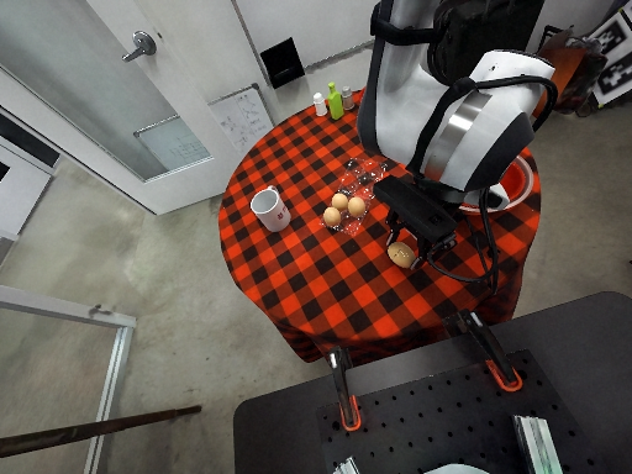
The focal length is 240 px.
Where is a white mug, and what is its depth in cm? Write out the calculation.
Position in the image: (269, 201)
Endpoints: (260, 191), (280, 230)
Apparent size = √((280 − 260)² + (230 − 191)²) = 44 px
Actual size ≈ 12.5 cm
Distance from the camera = focal length × actual size ÷ apparent size = 240 × 12.5 ÷ 44 = 68.2 cm
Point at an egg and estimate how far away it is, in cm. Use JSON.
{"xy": [406, 259], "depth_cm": 49.5}
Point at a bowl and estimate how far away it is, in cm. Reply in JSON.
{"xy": [517, 159], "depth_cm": 54.0}
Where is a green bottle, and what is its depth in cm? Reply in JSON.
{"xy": [333, 103], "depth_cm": 84.4}
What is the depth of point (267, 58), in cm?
141.0
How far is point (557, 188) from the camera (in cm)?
129.8
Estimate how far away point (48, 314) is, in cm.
121.1
